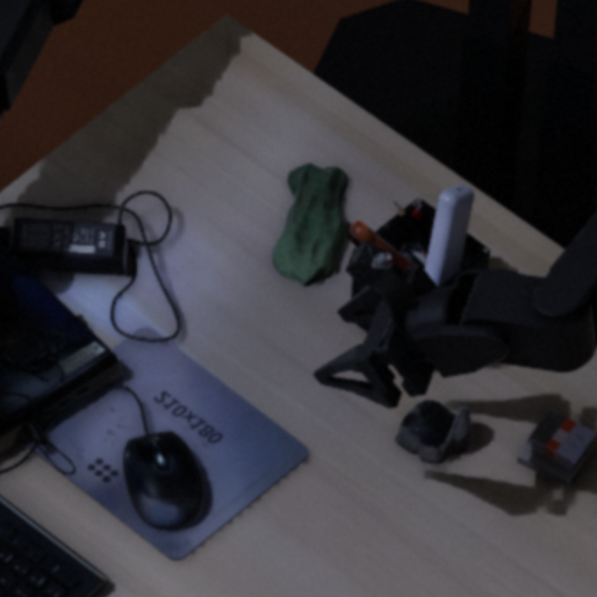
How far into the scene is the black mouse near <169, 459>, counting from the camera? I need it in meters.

Relative to the camera, the black mouse near <169, 459> sits at a depth of 3.5m.

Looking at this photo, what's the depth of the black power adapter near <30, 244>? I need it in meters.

From where the picture was taken, the black power adapter near <30, 244> is about 3.6m away.

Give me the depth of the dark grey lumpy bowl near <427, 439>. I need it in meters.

The distance from the camera to the dark grey lumpy bowl near <427, 439> is 3.5m.

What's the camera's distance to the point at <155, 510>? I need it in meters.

The z-distance from the camera to the point at <155, 510> is 3.4m.

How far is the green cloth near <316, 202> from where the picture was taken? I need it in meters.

The green cloth near <316, 202> appears at a camera distance of 3.7m.

